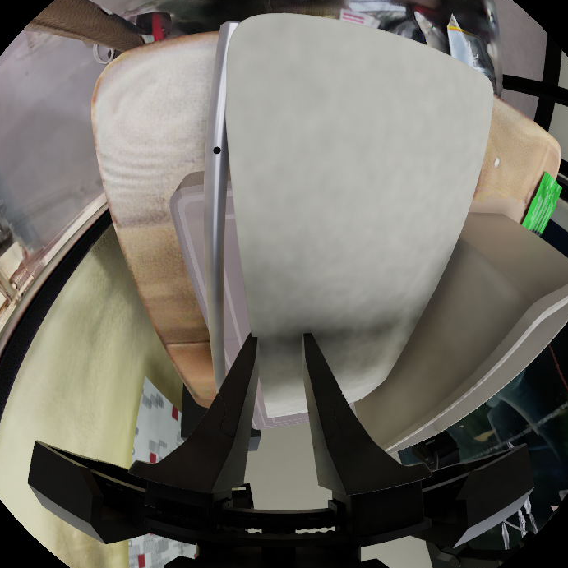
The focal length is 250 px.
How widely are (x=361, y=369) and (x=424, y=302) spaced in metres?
0.061

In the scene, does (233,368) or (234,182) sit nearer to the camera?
(234,182)

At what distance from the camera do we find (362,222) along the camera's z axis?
78 mm

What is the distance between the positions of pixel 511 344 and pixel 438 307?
56mm

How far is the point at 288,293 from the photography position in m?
0.094

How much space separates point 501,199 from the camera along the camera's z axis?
123 mm

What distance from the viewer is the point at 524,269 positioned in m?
0.075

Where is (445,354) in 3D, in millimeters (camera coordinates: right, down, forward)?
(87, 38, 110)

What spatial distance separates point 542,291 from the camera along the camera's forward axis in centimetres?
6.2

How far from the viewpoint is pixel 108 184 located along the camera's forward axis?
86mm

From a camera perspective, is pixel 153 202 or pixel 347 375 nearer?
pixel 153 202

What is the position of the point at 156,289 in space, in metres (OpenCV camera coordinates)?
(-0.074, 0.004, 0.131)

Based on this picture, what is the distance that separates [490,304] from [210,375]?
207mm

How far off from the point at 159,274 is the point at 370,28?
0.140 m

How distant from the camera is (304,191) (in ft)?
0.219

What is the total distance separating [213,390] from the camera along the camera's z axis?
221mm

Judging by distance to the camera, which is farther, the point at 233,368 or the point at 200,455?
the point at 233,368
